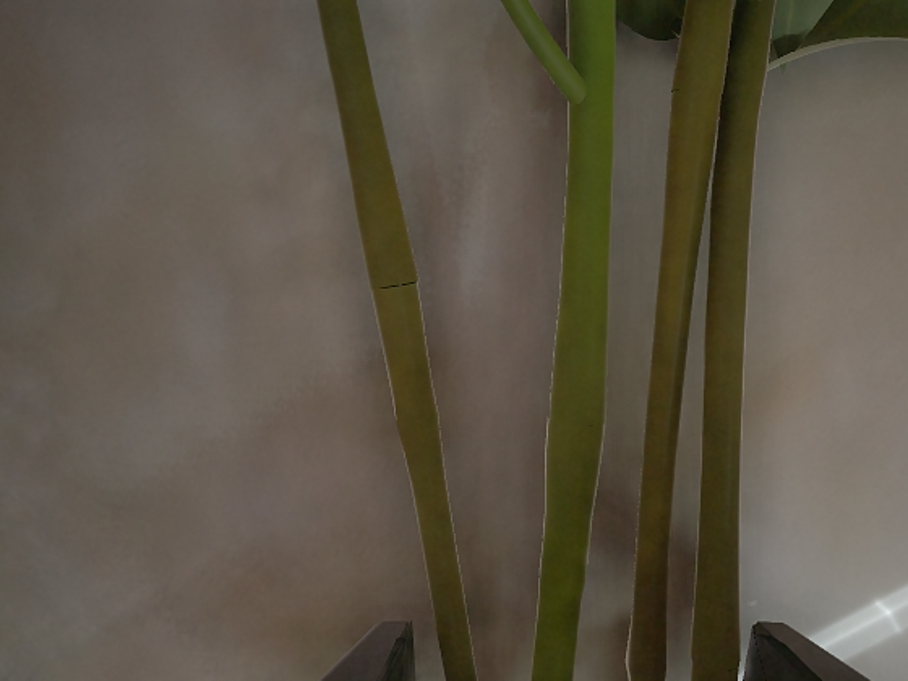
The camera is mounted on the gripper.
Q: I want to point straight at the point at column 506, row 505. In my camera view, up or down?
A: up
Q: Must the end effector translate rightward to align with the point at column 890, row 401? (yes/no)
A: Yes.
Q: What planar nudge makes the fingers point straight at the point at column 594, row 591 (inches)?
A: right: 0.1 and up: 0.2
Q: how much left or right till im lined up with the point at column 506, row 505
Give it in inches.
A: left: 0.4
Q: Which direction, up or down in its own view, must the hand go to point right at the point at column 890, row 401?
A: up
Q: What's the approach distance from the fingertips to the point at column 890, row 401 (inches)?
A: 0.6
